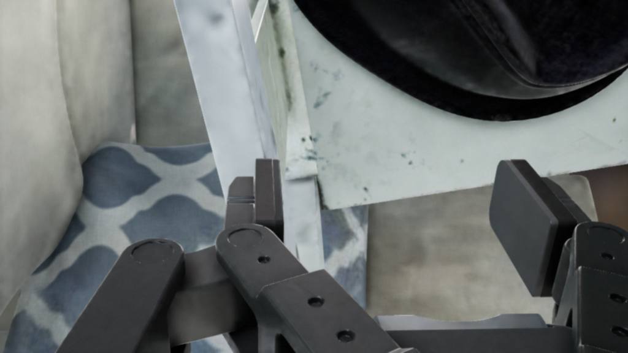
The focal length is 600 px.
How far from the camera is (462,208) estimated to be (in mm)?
688

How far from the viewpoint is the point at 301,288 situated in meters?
0.10

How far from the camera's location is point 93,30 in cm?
57.9

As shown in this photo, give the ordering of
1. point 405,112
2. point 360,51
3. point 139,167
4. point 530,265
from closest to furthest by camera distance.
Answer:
point 530,265 → point 360,51 → point 405,112 → point 139,167

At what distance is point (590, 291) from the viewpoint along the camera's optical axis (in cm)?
10.1

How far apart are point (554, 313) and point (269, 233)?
0.07 metres

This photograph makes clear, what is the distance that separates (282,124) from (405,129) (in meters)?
0.12

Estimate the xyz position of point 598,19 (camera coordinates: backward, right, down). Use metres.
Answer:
(-0.341, 0.163, -0.090)

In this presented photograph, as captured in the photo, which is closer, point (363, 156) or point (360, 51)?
point (360, 51)

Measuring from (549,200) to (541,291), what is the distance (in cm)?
2.2

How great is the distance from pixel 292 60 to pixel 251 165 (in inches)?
9.63

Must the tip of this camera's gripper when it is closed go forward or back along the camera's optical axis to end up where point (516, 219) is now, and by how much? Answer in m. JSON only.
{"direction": "back", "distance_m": 0.020}

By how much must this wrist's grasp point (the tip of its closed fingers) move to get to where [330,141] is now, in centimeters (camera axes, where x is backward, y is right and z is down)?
(-29.0, -0.7, -2.9)

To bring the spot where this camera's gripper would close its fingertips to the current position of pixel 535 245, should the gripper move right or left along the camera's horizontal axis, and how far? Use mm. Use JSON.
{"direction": "right", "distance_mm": 32}

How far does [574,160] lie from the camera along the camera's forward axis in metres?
0.48

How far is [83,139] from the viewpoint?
0.59m

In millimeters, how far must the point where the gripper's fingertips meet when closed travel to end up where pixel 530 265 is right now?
48

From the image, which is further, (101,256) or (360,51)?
(101,256)

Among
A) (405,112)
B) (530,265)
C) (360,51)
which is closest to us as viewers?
(530,265)

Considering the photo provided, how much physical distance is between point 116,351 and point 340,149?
38.3cm

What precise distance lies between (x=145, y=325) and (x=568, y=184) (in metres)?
0.74

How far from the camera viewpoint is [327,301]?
0.10 meters

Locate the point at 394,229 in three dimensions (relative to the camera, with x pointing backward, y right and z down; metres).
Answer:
(-0.666, 0.089, 0.059)

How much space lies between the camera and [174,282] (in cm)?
10.8

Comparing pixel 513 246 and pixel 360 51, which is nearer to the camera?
pixel 513 246

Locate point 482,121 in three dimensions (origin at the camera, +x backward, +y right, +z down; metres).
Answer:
(-0.460, 0.130, -0.042)

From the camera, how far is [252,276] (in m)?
0.11
